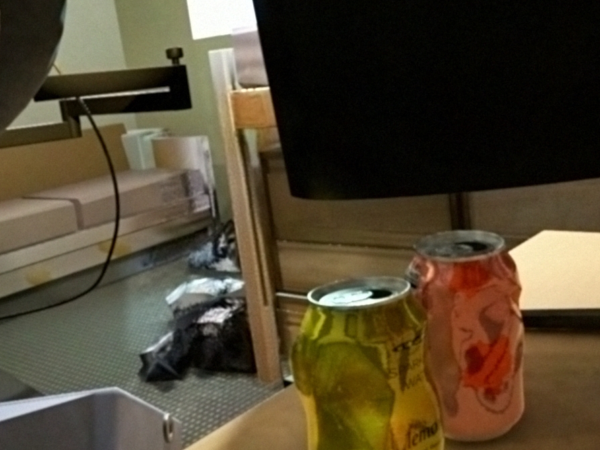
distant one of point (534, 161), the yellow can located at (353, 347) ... point (534, 161)
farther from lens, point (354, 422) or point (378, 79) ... point (378, 79)
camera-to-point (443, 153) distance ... 23.6 inches
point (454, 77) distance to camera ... 22.5 inches
